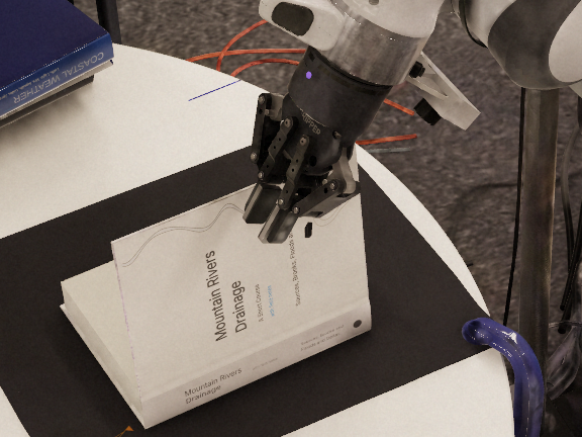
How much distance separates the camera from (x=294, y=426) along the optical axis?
1.791 m

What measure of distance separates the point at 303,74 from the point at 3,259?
514 mm

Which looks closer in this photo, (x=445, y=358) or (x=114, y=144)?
(x=445, y=358)

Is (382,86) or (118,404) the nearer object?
(382,86)

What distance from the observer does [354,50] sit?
1542 millimetres

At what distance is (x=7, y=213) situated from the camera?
2.027 m

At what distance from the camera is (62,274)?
1.954 meters

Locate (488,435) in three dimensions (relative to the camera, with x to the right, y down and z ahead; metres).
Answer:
(0.175, 0.192, 1.774)

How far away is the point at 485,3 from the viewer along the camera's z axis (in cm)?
154.1

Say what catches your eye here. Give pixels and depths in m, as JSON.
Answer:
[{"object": "blue clamp", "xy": [508, 346], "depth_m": 1.831}]

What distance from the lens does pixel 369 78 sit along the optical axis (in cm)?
155.2

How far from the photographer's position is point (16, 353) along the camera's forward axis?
1877 mm

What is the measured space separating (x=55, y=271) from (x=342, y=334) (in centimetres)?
30.1

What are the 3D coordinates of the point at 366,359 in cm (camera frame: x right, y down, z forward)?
(6.9, 13.0, 184.8)

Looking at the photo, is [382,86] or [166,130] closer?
[382,86]

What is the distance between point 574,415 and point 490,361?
0.863 meters

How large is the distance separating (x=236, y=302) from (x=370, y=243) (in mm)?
239

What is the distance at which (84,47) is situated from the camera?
6.847 ft
